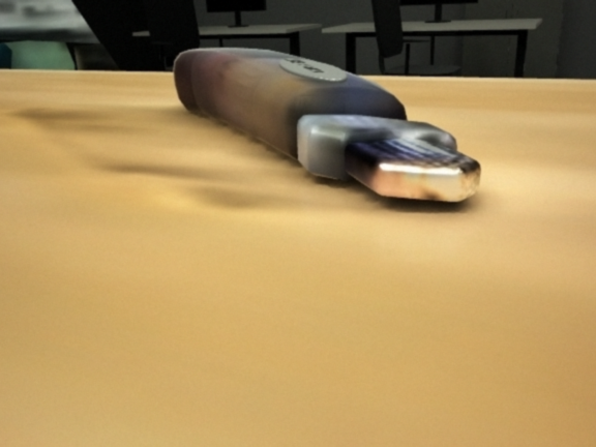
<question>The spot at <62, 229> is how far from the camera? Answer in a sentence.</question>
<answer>The z-distance from the camera to the spot at <62, 229> is 13.3cm.</answer>
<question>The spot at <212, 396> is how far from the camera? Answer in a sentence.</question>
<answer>The z-distance from the camera to the spot at <212, 396> is 7.5cm.</answer>
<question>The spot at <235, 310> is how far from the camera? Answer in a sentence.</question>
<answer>The z-distance from the camera to the spot at <235, 310> is 9.5cm.</answer>
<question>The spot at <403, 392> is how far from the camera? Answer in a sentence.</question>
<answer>The z-distance from the camera to the spot at <403, 392> is 7.5cm.</answer>
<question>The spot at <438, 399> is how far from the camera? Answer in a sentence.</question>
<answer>The z-distance from the camera to the spot at <438, 399> is 7.3cm.</answer>
